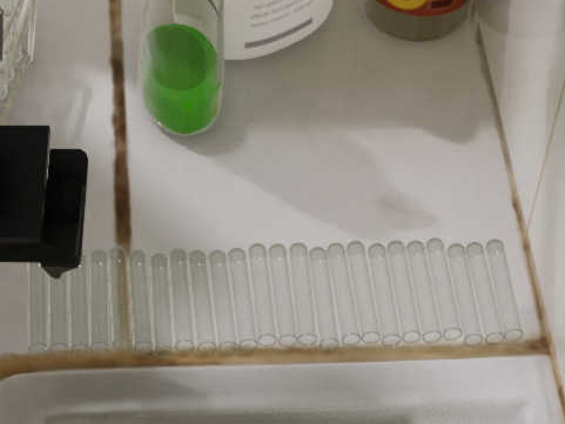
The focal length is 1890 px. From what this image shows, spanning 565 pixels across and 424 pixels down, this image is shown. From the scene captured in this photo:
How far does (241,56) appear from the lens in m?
1.235

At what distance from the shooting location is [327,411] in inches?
41.61

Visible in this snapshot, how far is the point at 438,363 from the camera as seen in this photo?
42.60 inches

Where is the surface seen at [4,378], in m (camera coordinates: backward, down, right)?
(-1.057, 0.094, -0.157)

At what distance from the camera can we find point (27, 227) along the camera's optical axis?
935mm

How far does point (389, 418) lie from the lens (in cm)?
106.4

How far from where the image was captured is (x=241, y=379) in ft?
3.492

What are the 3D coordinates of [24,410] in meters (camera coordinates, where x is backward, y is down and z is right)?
(-1.040, 0.110, -0.143)

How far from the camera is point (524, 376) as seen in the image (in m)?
1.080

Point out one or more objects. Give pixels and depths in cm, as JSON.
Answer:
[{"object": "clear glass tube", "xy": [34, 274], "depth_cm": 109.5}]

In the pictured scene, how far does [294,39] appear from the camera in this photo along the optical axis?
1.247m
